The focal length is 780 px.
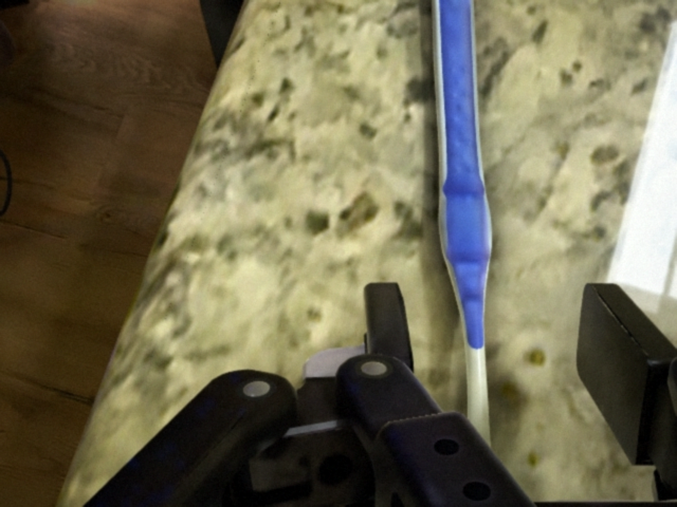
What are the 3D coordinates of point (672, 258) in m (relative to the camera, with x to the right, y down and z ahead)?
(0.087, 0.001, 0.203)

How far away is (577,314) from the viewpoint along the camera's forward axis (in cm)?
20.0

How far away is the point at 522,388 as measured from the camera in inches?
7.75

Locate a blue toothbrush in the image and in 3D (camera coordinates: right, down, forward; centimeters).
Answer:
(457,211), at (3.0, -1.0, 19.4)

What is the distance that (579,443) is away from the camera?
0.637 ft

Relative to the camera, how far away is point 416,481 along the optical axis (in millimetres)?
89

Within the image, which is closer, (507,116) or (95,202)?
(507,116)

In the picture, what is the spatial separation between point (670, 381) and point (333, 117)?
0.12 meters

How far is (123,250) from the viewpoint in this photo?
1.06 m

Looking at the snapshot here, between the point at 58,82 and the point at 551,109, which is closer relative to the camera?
the point at 551,109

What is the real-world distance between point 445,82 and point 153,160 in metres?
0.93

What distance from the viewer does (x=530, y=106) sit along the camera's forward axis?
0.21 meters

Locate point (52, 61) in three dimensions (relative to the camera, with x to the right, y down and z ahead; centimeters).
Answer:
(-40.6, -27.3, 110.8)

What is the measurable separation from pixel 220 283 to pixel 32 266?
93.1cm

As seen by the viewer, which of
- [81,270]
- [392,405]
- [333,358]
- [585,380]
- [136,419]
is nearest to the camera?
[392,405]

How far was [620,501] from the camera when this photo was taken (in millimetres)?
97

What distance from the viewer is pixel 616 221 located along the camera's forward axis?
0.20m

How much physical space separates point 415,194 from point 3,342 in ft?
3.13
